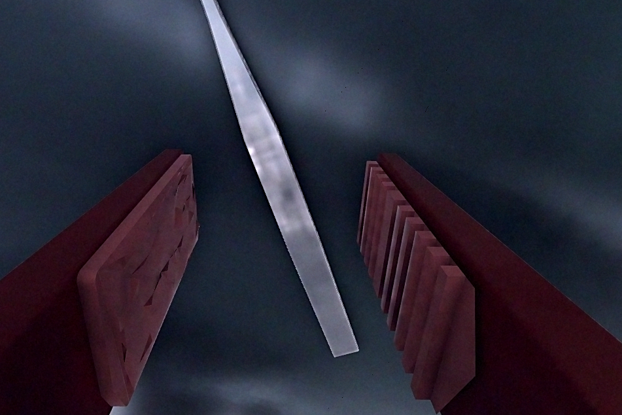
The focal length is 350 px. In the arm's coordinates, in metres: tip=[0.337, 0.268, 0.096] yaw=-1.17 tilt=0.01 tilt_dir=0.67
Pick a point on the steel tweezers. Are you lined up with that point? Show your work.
Steel tweezers: pixel (334, 315)
Spot straight below the gripper: (280, 184)
Offset right in the picture ~ 0.018 m
Offset up in the picture ~ -0.042 m
Picture right, in the arm's axes = (cos(yaw), sin(yaw)) = (cos(-1.17), sin(-1.17)) = (0.390, -0.921)
Picture up, in the arm's axes = (-sin(yaw), cos(yaw)) = (0.921, 0.390)
Move = offset right * picture right + offset up * picture up = 0.018 * (0.390, -0.921) + (-0.042) * (0.921, 0.390) = (-0.032, -0.033) m
New position = tip + move = (0.337, 0.268) + (-0.032, -0.033) = (0.305, 0.235) m
Length of the move = sqrt((-0.032)**2 + (-0.033)**2) = 0.046 m
Lined up (within 0.02 m)? 0.046 >= 0.02, so no
